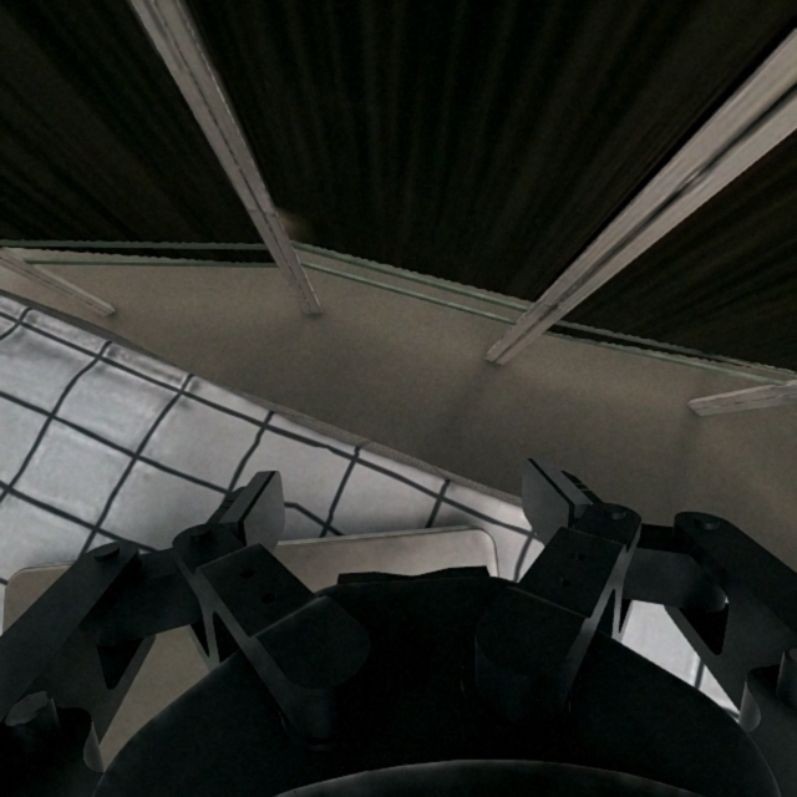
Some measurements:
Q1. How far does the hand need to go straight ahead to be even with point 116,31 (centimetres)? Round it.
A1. 26 cm

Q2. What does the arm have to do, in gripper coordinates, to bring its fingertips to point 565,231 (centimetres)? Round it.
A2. 19 cm right; 14 cm up; 34 cm forward

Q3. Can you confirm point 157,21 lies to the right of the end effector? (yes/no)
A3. No

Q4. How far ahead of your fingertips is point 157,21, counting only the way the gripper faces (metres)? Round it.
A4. 0.24 m

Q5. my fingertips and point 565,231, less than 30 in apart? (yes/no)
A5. Yes

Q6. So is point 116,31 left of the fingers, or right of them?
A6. Left

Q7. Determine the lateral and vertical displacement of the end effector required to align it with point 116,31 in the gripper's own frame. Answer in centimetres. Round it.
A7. 22 cm left; 28 cm up

